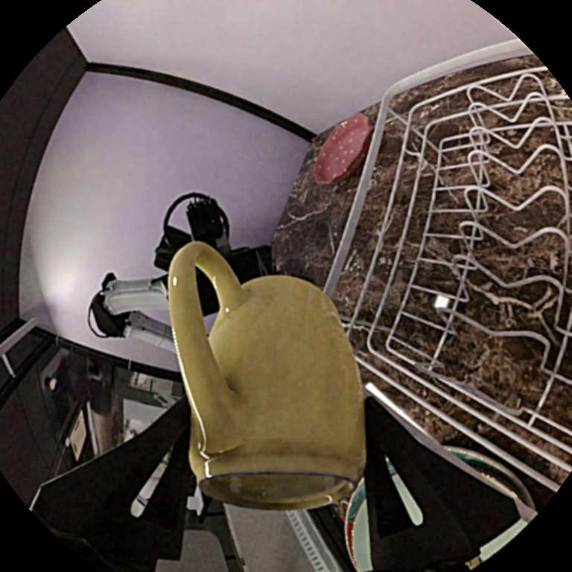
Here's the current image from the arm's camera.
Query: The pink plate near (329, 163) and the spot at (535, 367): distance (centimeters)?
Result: I'd say 55.5 cm.
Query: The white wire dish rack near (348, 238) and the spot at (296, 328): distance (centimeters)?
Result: I'd say 14.1 cm.
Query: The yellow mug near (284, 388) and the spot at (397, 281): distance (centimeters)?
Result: I'd say 25.5 cm.
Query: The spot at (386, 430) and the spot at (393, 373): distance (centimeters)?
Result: I'd say 20.3 cm.
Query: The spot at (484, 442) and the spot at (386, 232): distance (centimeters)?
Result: I'd say 29.1 cm.
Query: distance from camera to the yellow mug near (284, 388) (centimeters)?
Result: It's 6.5 cm away.
